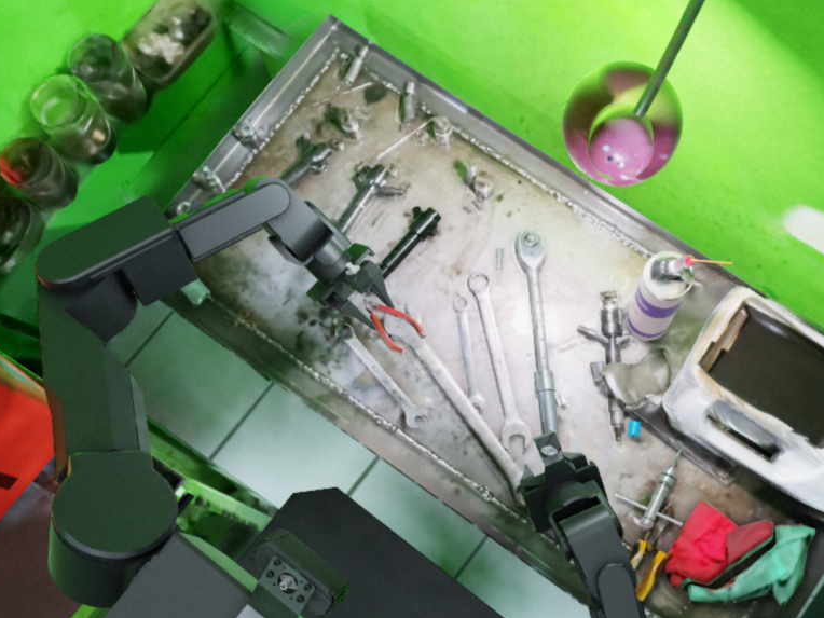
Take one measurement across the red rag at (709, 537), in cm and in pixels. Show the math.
Real size: about 9.3 cm
Opposite edges: (692, 513), (731, 568)
Size in the image = sqrt((731 - 692)^2 + (568 - 513)^2) = 67 px
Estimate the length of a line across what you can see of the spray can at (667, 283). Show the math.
Real size: about 6.9 cm
Opposite edges: (646, 263), (683, 299)
Size in the image = sqrt((683 - 646)^2 + (299 - 263)^2) = 52 px
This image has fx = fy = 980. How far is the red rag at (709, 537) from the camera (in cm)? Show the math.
Distance = focal length * real size / size in the image = 980 * 9.3 / 67 = 136.0 cm
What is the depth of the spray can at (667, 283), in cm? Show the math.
Distance = focal length * real size / size in the image = 980 * 6.9 / 52 = 130.0 cm
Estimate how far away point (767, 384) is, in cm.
139.4
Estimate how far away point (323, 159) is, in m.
1.550
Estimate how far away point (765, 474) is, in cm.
137.8
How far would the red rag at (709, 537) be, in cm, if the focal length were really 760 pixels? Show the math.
Distance = focal length * real size / size in the image = 760 * 9.3 / 67 = 105.5 cm
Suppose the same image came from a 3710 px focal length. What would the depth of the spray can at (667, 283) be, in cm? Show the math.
Distance = focal length * real size / size in the image = 3710 * 6.9 / 52 = 492.3 cm
